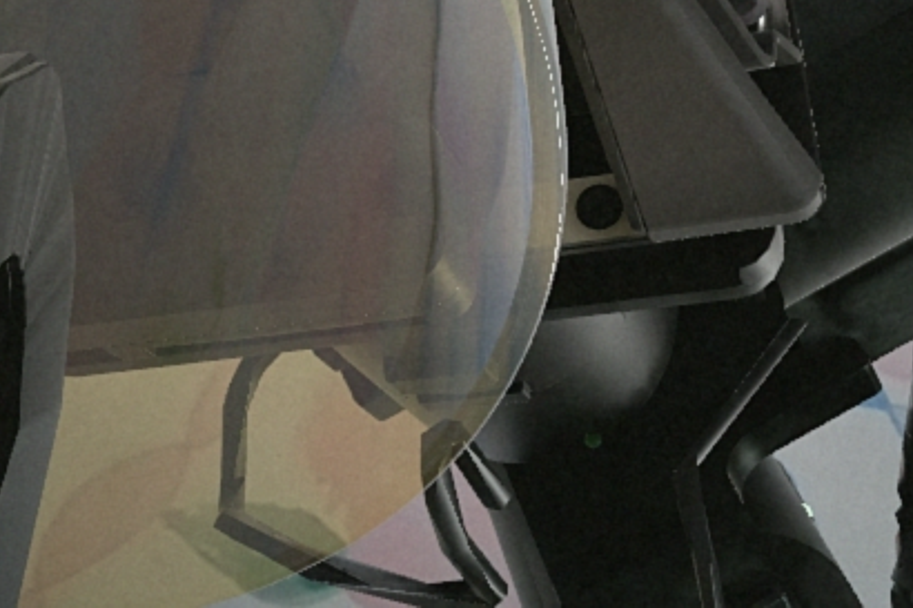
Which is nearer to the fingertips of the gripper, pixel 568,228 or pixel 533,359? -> pixel 568,228
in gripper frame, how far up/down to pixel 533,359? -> down: 11.1 cm
